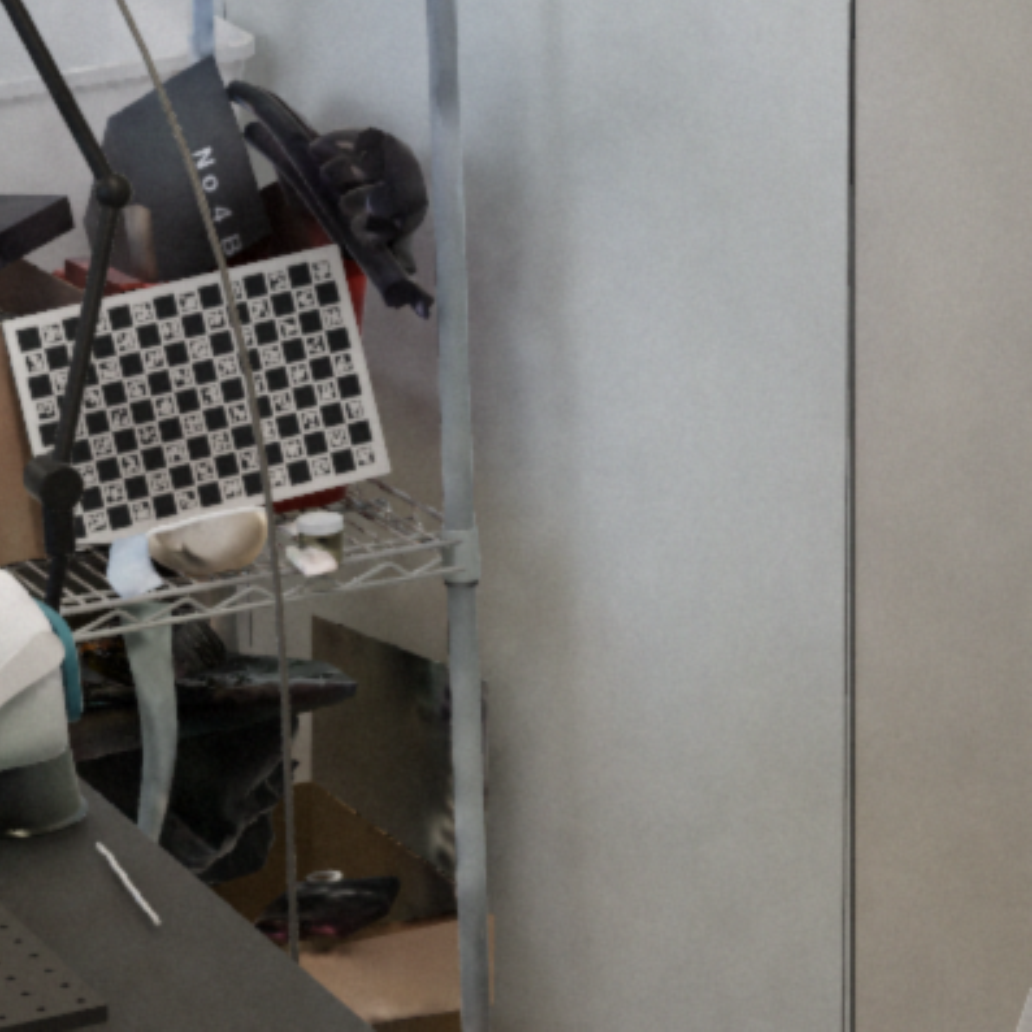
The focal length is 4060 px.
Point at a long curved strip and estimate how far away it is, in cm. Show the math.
Position in the image: (144, 656)
Opposite edges: (146, 629), (161, 830)
Span in pixels = √((161 − 146)² + (830 − 629)²) = 202 px
True span ≈ 16.8 cm
Depth = focal length × true span / span in pixels = 4060 × 16.8 / 202 = 337.7 cm
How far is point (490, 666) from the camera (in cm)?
363.8
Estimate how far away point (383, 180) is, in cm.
336.7
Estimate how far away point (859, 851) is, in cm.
308.8
